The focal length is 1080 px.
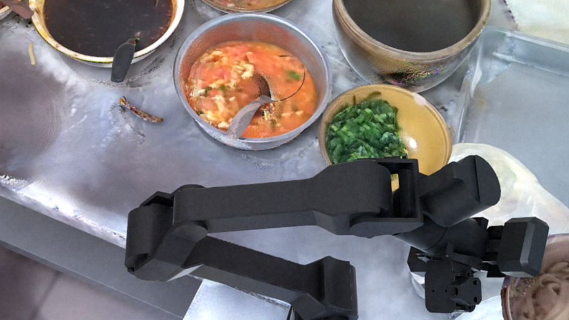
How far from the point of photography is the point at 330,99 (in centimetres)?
164.9

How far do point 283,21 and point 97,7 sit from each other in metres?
0.29

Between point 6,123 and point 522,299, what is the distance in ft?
2.59

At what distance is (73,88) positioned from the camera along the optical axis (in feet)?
5.32

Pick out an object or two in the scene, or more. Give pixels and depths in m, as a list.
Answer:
- brown curved stick [139,114]: 1.599 m
- grey ladle [247,115]: 1.537 m

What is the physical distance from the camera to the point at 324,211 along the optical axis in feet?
3.63

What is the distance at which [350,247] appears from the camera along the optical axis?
1.52 meters

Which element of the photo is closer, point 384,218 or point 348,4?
point 384,218

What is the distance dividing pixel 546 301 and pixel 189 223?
424 millimetres

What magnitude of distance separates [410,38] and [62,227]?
87.2 centimetres

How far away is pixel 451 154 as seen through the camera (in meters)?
1.53

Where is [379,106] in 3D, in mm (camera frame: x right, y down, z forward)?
(140, -78, 1586)

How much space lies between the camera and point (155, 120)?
1.60 meters

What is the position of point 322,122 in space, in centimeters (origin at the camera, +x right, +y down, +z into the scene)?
(5.5, -5.3, 154.2)

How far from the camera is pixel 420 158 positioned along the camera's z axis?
1.58 meters

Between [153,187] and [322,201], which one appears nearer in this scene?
[322,201]

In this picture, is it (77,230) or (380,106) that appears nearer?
(380,106)

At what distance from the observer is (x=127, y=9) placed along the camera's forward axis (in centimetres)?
165.0
